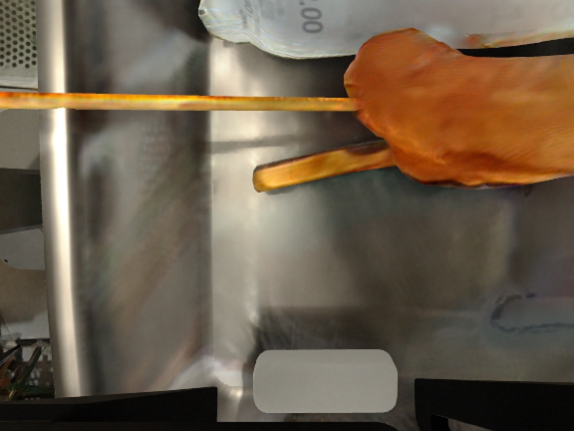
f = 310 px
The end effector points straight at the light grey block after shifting 0.2 inches to the left and 0.2 inches up.
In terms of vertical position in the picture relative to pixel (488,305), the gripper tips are further down.
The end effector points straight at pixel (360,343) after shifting 0.8 inches to the right and 0.6 inches up.
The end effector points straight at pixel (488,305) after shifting 2.9 inches to the right and 1.3 inches up.
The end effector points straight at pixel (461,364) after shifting 2.5 inches to the right and 0.3 inches up.
